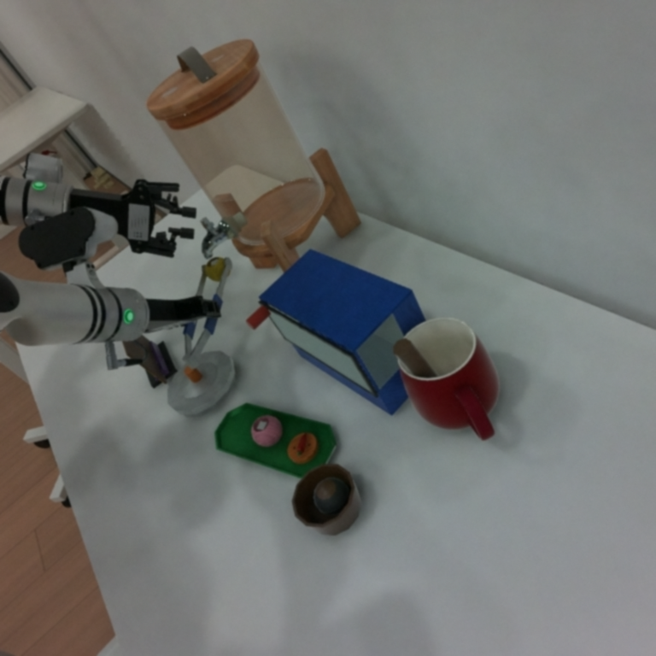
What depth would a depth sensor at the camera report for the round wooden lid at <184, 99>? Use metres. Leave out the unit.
0.632
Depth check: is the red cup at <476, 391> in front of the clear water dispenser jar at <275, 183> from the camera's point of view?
yes
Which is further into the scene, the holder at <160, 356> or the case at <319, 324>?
holder
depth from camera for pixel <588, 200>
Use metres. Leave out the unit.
0.517
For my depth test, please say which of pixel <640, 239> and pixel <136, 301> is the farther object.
pixel <136, 301>
